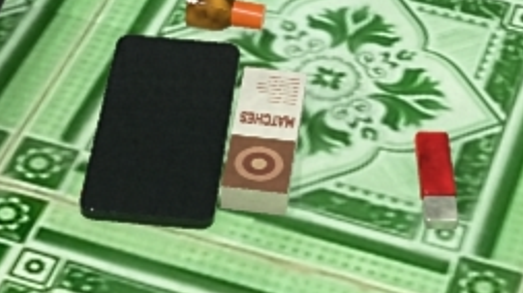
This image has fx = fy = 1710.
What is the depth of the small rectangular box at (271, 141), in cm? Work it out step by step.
Actual size ~ 5.4 cm
Opposite edges: (231, 135), (297, 146)
Apparent size = sqrt((297 - 231)**2 + (146 - 135)**2) = 67 px
Distance from the camera = focal length * actual size / apparent size = 1710 * 5.4 / 67 = 137.8 cm
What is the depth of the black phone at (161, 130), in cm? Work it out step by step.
Actual size ~ 10.8 cm
Opposite edges: (97, 121), (227, 141)
Apparent size = sqrt((227 - 97)**2 + (141 - 121)**2) = 132 px
Distance from the camera = focal length * actual size / apparent size = 1710 * 10.8 / 132 = 139.9 cm
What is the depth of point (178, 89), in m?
1.422
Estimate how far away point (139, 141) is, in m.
1.379
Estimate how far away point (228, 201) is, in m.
1.339
